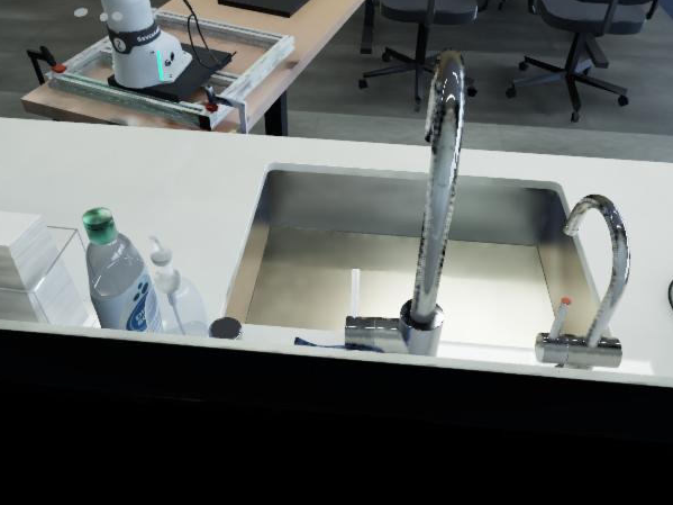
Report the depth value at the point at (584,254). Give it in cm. 92.7
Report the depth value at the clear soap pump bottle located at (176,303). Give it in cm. 67.1
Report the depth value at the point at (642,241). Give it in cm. 95.4
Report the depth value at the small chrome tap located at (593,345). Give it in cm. 68.6
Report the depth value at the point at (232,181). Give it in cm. 104.6
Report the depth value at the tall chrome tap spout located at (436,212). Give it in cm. 55.7
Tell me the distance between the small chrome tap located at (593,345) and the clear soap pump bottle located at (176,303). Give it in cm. 50.1
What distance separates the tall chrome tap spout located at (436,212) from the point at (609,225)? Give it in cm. 21.9
